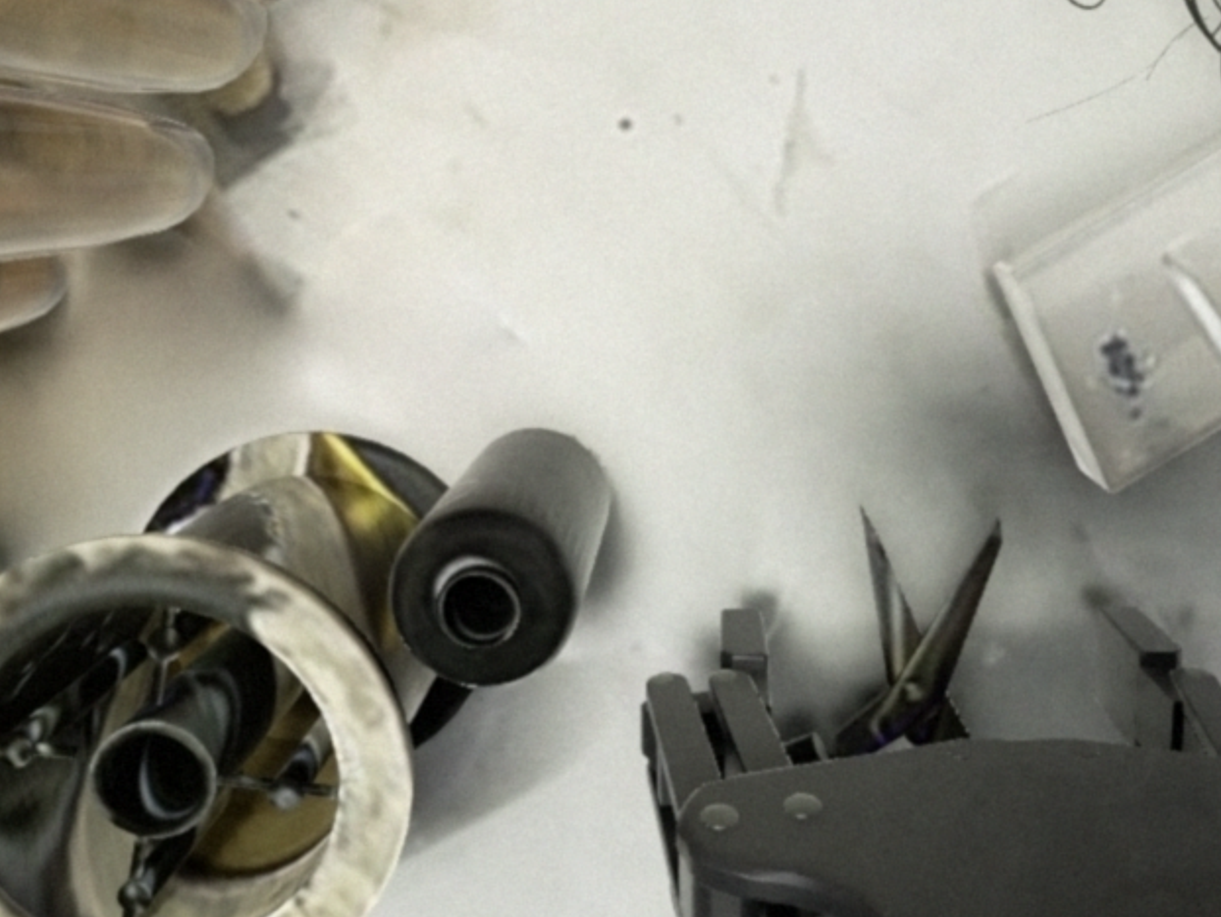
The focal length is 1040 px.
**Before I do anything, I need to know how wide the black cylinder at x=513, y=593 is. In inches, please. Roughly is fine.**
about 1 inch

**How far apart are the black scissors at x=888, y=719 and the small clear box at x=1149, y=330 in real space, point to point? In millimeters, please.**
about 94 millimeters

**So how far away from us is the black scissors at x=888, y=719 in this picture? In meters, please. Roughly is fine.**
about 0.21 meters

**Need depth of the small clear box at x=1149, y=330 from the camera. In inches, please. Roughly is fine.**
about 8 inches

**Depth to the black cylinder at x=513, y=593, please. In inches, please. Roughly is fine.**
about 6 inches

